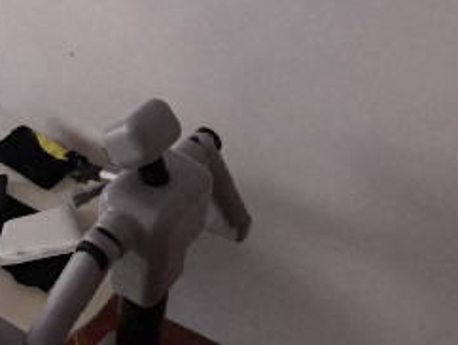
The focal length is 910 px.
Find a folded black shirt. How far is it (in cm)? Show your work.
Position in the image: (33, 160)
Edges: (4, 138), (65, 175)
Size in the image = √((65 − 4)² + (175 − 138)²) = 71 px
Actual size ≈ 23.9 cm
Depth = focal length × actual size / size in the image = 910 × 23.9 / 71 = 306.3 cm
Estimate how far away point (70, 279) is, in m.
2.045
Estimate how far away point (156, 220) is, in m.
2.087
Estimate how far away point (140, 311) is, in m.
2.397
